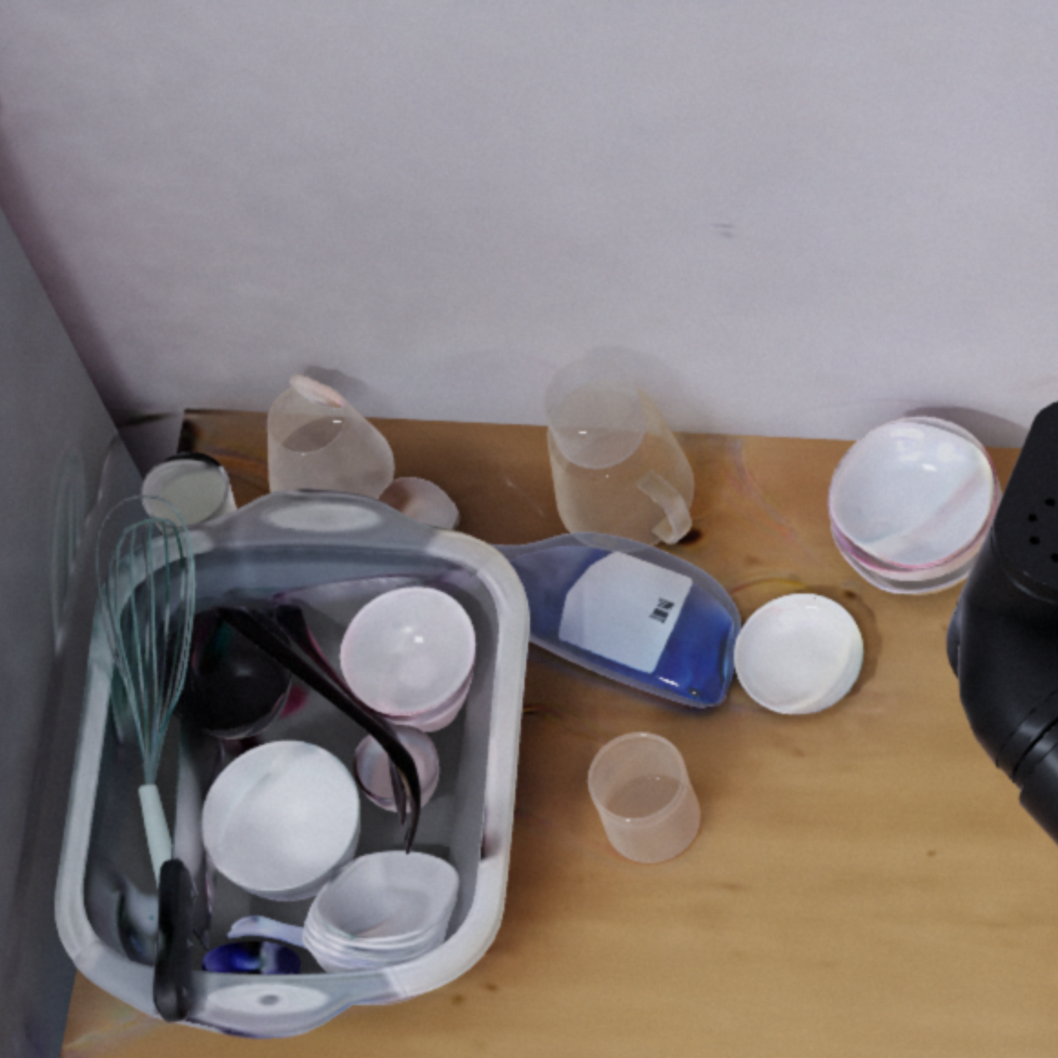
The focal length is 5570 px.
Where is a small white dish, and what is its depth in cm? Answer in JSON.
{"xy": [778, 640], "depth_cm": 368.5}
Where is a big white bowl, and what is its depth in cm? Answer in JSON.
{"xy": [314, 822], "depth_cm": 366.8}
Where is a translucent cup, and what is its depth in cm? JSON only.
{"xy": [654, 782], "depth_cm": 366.1}
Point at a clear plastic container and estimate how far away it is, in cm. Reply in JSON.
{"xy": [610, 503], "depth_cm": 368.8}
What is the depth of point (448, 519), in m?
3.74
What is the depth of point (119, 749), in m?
3.64
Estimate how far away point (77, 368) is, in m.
3.69
